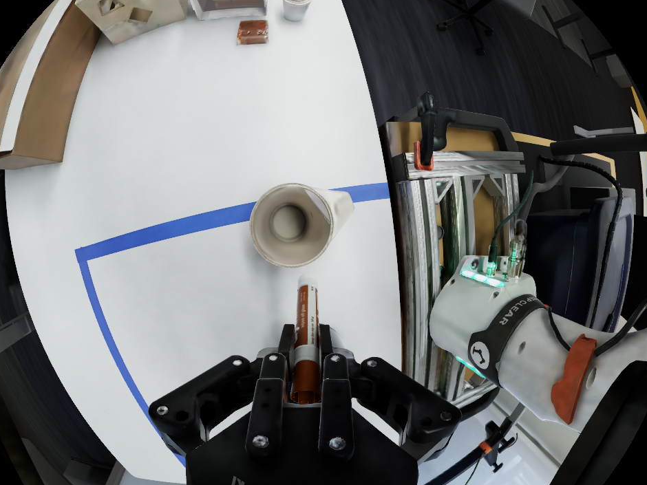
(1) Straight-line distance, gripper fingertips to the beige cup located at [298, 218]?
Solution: 20.0 centimeters.
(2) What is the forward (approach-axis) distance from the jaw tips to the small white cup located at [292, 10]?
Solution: 17.3 centimeters along the approach axis.
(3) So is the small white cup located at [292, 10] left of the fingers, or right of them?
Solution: The small white cup located at [292, 10]? left.
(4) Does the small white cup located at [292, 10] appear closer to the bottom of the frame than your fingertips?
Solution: No.
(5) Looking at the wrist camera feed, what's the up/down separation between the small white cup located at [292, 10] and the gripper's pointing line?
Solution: Around 39.6 centimeters up, I think.
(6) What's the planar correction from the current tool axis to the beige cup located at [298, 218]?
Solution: Go 1.6 centimeters left and 6.8 centimeters up.
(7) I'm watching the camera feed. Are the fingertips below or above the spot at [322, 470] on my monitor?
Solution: The fingertips appear above the spot at [322, 470] in the 2D image.
